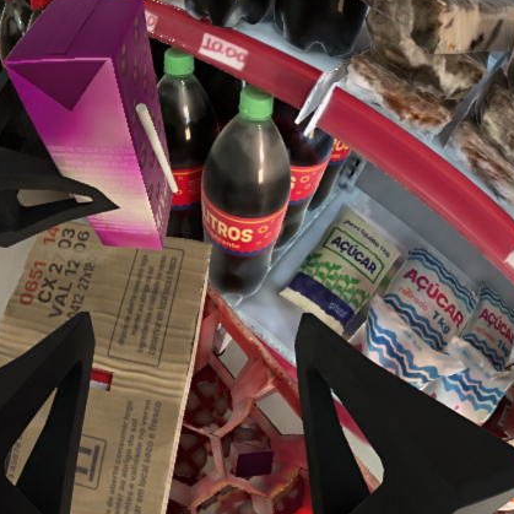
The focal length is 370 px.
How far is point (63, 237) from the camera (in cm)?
32.2
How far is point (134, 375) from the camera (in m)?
0.27
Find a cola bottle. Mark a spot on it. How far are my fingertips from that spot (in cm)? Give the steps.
Where the fingertips would meet: at (194, 329), depth ~ 11.3 cm
Cola bottle: at (238, 189), depth ~ 35.2 cm
Forward = object depth - fingertip depth = 35.2 - 11.3 = 23.9 cm
Right of the fingertips ~ 3.1 cm
Down from the fingertips ~ -8.9 cm
Straight-line distance = sqrt(forward**2 + right**2 + down**2) = sqrt(23.9**2 + 3.1**2 + (-8.9)**2) = 25.7 cm
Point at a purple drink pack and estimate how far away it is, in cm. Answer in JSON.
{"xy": [82, 77], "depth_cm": 10.1}
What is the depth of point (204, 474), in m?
0.61
